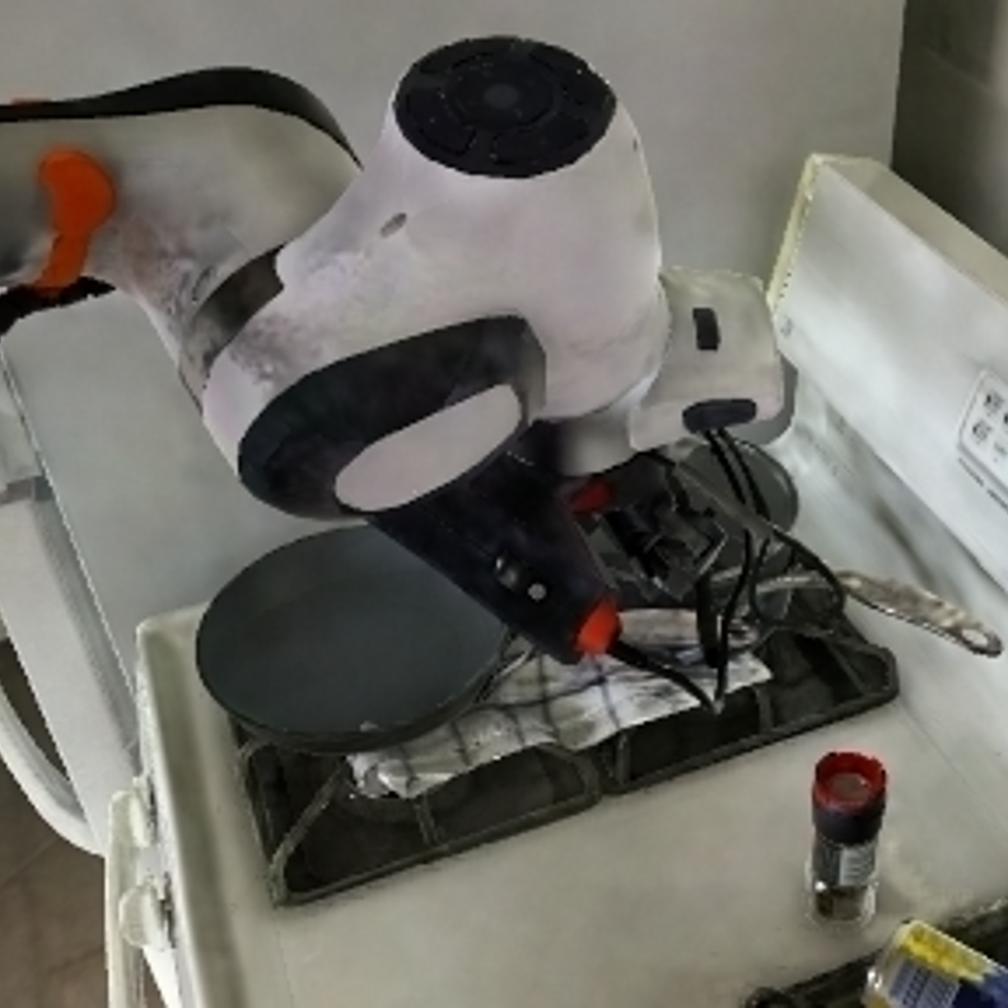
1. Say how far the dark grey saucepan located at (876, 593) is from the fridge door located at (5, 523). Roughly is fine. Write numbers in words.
Twenty-four inches
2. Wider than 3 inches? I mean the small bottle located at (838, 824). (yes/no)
No
